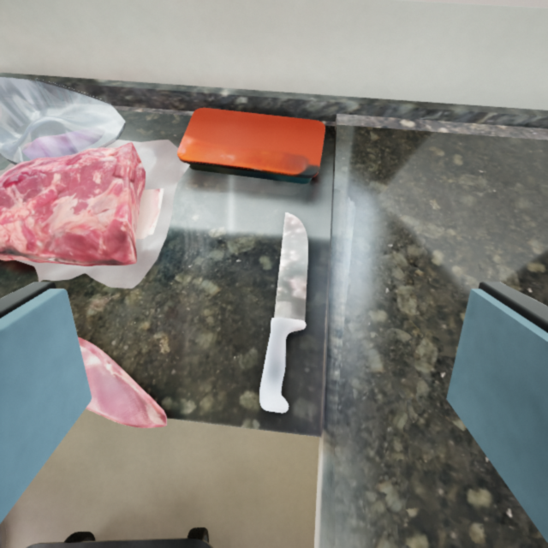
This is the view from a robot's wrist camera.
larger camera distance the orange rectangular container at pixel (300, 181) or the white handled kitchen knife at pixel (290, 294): orange rectangular container
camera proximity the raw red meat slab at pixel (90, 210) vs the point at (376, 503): point at (376, 503)
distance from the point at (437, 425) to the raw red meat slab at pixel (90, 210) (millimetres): 600
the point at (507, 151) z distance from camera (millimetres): 641
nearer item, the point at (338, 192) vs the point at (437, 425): point at (437, 425)
